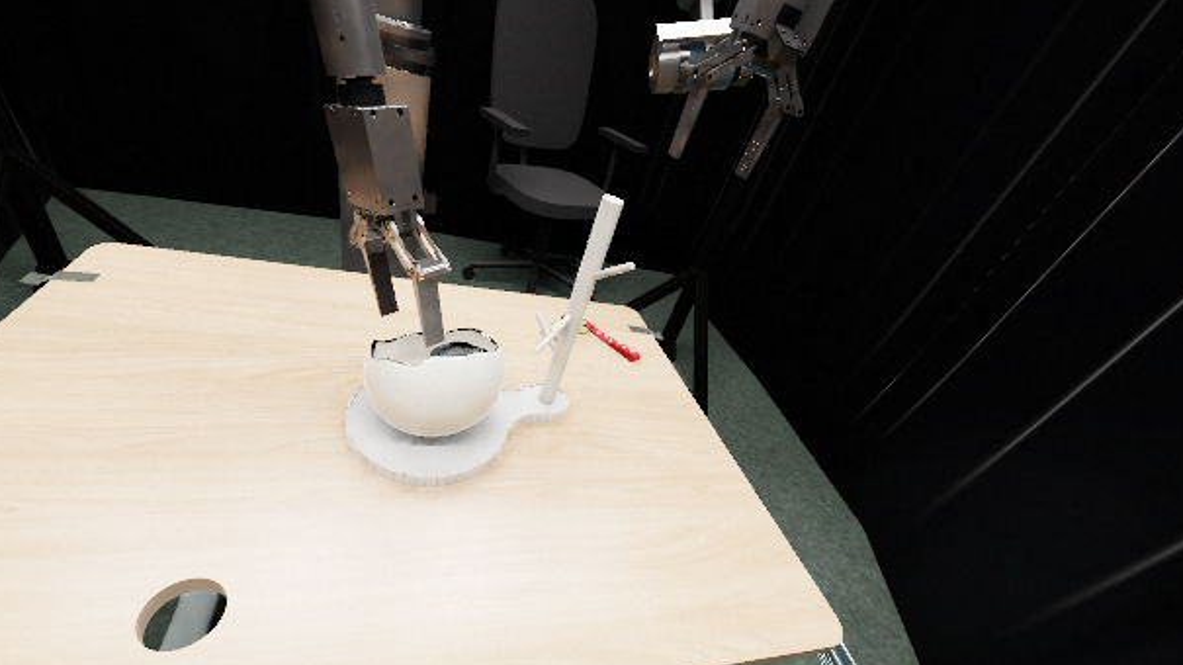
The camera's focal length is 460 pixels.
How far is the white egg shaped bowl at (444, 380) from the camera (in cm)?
42.4
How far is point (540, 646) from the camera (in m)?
0.36
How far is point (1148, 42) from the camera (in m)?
0.99
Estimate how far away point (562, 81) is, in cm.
191.7
